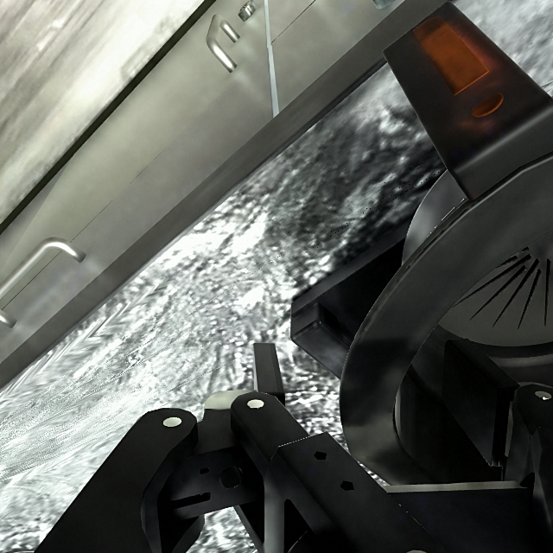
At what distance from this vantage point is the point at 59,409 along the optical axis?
30.9cm

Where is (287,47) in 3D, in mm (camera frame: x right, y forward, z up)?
(7, 345, 150)

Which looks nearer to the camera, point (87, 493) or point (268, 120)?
point (87, 493)

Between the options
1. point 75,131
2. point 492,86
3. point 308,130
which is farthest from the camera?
point 75,131

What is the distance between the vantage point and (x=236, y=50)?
474 millimetres

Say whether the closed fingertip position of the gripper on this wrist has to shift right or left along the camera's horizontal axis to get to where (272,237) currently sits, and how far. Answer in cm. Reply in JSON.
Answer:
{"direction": "left", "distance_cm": 2.8}

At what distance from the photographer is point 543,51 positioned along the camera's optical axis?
193 millimetres

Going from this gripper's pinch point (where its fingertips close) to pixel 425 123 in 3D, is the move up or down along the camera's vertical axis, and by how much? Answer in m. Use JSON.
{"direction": "up", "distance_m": 0.068}

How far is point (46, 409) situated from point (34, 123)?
2.915ft

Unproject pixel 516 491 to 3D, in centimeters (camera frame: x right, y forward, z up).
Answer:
(4.4, 9.6, -3.9)

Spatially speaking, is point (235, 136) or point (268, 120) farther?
point (235, 136)

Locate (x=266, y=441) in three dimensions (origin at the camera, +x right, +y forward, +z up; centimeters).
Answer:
(-0.2, 10.5, -3.3)

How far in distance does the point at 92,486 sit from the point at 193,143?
308 millimetres

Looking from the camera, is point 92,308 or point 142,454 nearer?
point 142,454

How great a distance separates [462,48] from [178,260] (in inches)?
5.92

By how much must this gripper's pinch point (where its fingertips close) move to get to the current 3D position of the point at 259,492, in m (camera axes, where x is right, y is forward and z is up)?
(-0.030, -0.054, -0.019)

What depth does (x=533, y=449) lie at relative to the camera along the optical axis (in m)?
0.103

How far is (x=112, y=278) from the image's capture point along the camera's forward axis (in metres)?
0.270

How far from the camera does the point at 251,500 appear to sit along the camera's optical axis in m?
0.118

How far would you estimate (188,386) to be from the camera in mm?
299

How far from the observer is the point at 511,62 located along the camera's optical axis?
0.126 m

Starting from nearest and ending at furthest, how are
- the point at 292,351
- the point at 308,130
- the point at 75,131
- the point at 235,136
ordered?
the point at 308,130 → the point at 292,351 → the point at 235,136 → the point at 75,131

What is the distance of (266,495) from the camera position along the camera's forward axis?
0.338 feet

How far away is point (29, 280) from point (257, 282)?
0.353 meters

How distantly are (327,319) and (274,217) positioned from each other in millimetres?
53

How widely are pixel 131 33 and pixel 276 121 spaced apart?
832 mm

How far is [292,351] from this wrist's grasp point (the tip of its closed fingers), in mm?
114
